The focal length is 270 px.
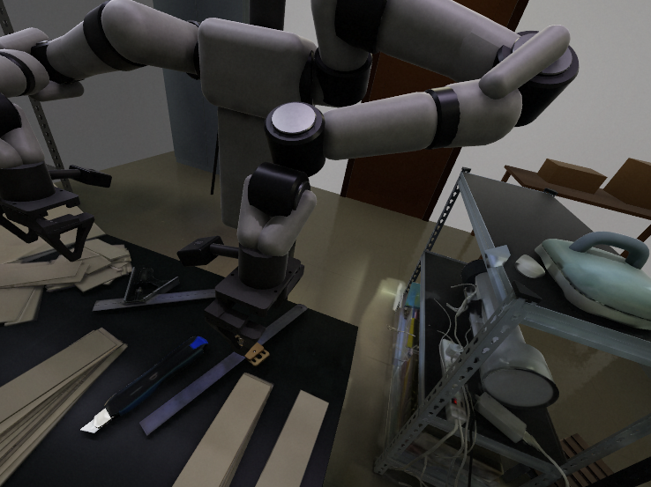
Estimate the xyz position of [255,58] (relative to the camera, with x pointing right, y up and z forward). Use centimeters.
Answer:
(-11.4, 29.9, 44.1)

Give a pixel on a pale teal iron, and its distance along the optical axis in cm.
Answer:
(631, 290), 50.7 cm

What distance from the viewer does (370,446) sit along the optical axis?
113.3 centimetres

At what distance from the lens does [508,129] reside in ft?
1.000

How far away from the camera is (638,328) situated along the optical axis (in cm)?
50.0

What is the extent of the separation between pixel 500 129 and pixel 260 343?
47.2 centimetres

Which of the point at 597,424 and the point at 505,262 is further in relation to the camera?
the point at 597,424

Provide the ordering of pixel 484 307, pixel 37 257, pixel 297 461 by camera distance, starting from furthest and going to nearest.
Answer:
1. pixel 484 307
2. pixel 37 257
3. pixel 297 461

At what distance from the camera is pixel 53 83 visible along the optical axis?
1.732ft

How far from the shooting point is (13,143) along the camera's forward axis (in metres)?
0.345

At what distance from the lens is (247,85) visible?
0.466 m

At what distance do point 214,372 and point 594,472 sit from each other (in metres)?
1.482

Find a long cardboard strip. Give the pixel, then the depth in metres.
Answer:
[96, 347], 0.418 metres

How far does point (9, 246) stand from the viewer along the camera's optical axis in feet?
1.918

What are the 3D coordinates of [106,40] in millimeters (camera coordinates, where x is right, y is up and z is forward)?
(-342, 316, 422)

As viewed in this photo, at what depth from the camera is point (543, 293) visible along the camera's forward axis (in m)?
0.559

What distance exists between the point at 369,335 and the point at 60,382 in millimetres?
1442

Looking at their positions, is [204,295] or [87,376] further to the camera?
[204,295]

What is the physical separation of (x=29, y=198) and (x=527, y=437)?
1191mm
